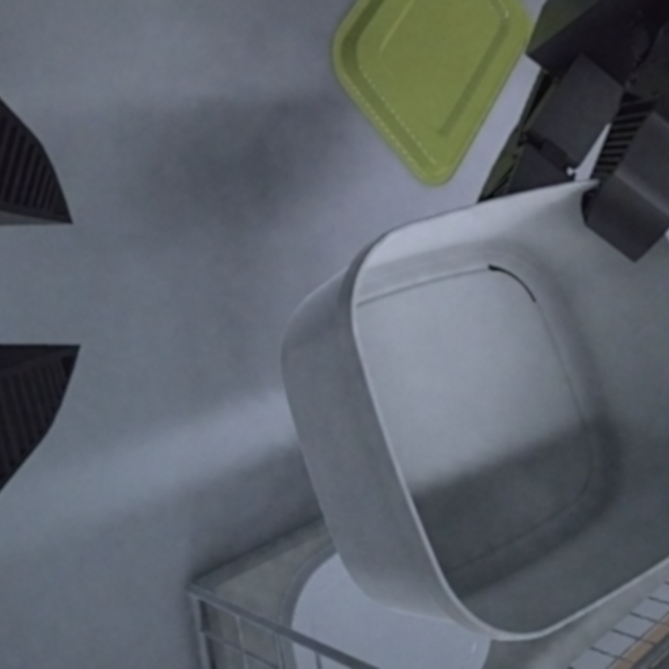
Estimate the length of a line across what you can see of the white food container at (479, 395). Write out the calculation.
Actual size ≈ 11.6 cm
Edge pixels: (439, 214), (588, 611)
Apparent size = √((588 − 439)² + (611 − 214)²) = 424 px
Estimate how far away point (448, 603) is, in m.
0.218
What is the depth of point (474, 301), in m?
0.321
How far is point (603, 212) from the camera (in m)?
0.282
